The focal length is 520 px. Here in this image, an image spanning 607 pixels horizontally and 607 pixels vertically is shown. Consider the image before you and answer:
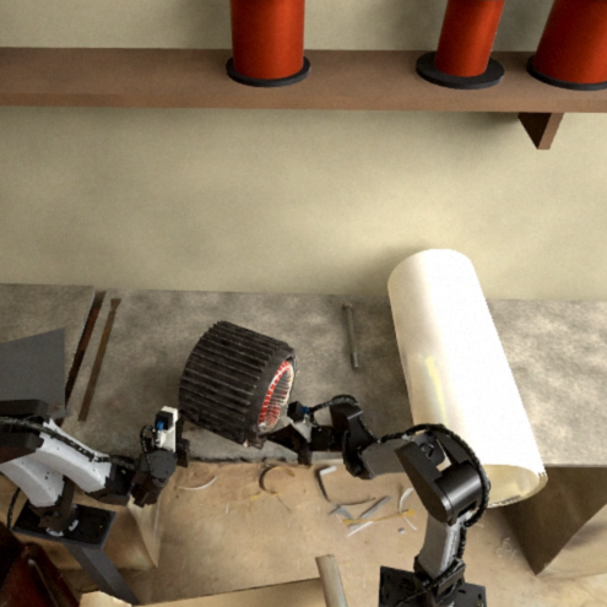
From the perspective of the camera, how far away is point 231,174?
4.424 ft

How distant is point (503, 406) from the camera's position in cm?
109.3

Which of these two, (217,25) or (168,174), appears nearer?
(217,25)

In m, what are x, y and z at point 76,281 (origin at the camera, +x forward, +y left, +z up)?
(1.618, 0.726, 0.071)

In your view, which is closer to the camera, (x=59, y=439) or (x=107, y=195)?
(x=59, y=439)

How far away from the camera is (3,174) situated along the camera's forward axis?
134.1cm

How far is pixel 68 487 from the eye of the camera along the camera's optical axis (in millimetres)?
1021

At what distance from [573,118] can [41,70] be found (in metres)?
1.180

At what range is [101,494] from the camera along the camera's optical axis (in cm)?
96.1

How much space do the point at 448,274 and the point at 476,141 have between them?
328mm

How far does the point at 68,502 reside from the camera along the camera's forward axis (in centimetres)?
101.3

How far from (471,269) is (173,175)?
0.832 metres

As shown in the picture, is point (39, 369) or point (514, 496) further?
point (39, 369)

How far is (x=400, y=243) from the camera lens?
151.5 cm

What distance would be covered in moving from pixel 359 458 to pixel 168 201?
852 mm

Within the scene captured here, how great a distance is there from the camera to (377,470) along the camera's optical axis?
97.2 cm

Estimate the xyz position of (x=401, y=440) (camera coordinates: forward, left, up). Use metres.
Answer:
(0.899, -0.169, -0.237)

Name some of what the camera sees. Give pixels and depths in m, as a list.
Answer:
- motor stator (231, 369): 1.118 m
- dark grey sheet (7, 370): 1.369 m
- long flat brown strip (110, 315): 1.540 m
- cream sheet roll (440, 291): 1.322 m
